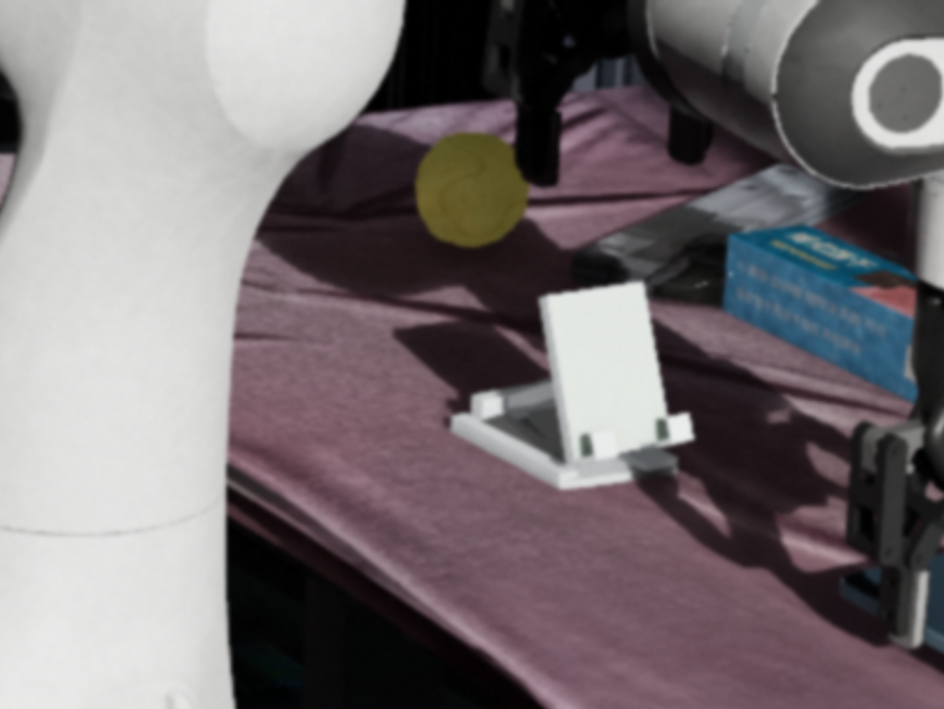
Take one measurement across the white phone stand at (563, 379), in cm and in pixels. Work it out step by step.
Real size ≈ 9.7 cm
Edge pixels: (551, 294), (579, 487)
Size in the image = √((579 - 551)² + (487 - 294)²) = 195 px
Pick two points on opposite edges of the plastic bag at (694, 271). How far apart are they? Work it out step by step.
Real size ≈ 4.4 cm
Edge pixels: (653, 271), (728, 271)
Size in the image = 728 - 653 = 75 px
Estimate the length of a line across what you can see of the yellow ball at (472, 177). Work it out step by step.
Real size ≈ 6.7 cm
Edge pixels: (472, 133), (472, 246)
Size in the image = 246 - 133 = 113 px
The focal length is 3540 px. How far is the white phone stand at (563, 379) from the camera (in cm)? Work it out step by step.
Depth = focal length × real size / size in the image = 3540 × 9.7 / 195 = 176.1 cm
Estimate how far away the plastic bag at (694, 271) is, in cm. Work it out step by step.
Depth = focal length × real size / size in the image = 3540 × 4.4 / 75 = 207.7 cm
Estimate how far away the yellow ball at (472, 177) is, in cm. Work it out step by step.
Depth = focal length × real size / size in the image = 3540 × 6.7 / 113 = 209.9 cm
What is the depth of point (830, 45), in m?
1.404
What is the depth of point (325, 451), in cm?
179.0
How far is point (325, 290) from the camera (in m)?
2.049
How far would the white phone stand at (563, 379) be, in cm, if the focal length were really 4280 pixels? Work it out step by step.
Depth = focal length × real size / size in the image = 4280 × 9.7 / 195 = 212.9 cm
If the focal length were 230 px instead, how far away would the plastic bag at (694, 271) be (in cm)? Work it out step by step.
Depth = focal length × real size / size in the image = 230 × 4.4 / 75 = 13.5 cm
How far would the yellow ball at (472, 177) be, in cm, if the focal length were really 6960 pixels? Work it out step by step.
Depth = focal length × real size / size in the image = 6960 × 6.7 / 113 = 412.7 cm
